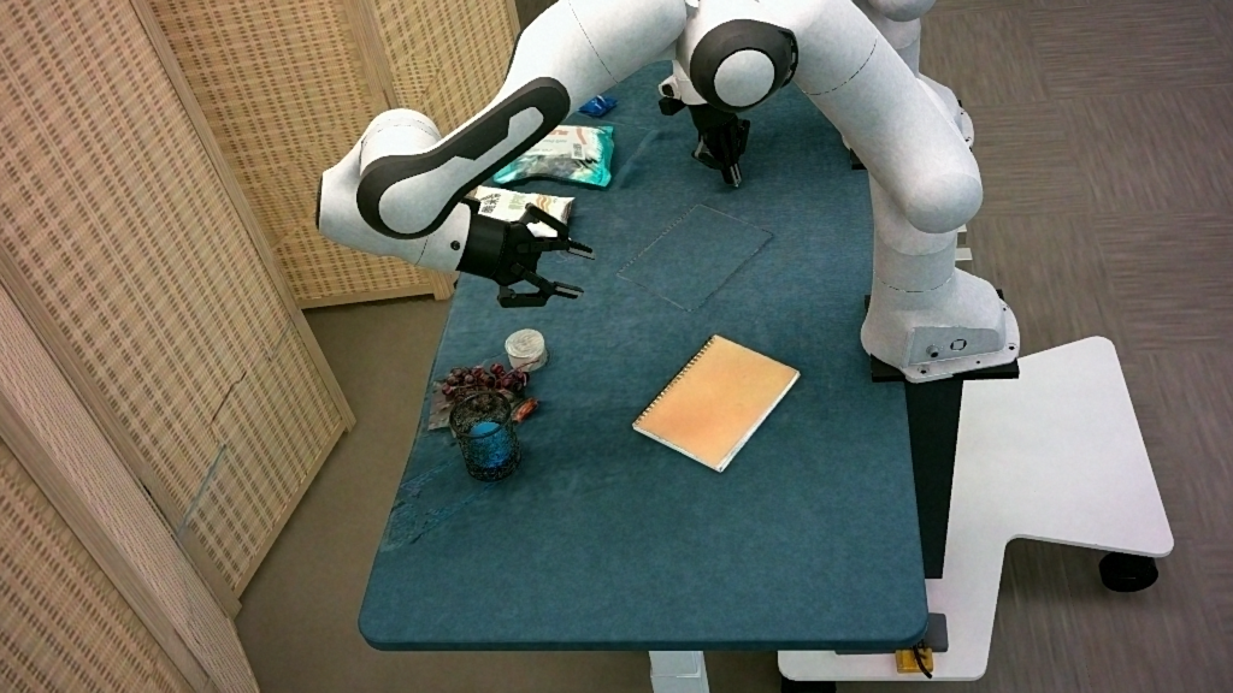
width across the black mesh pen cup: 0.08 metres
longest extent of the black mesh pen cup: 0.13 metres
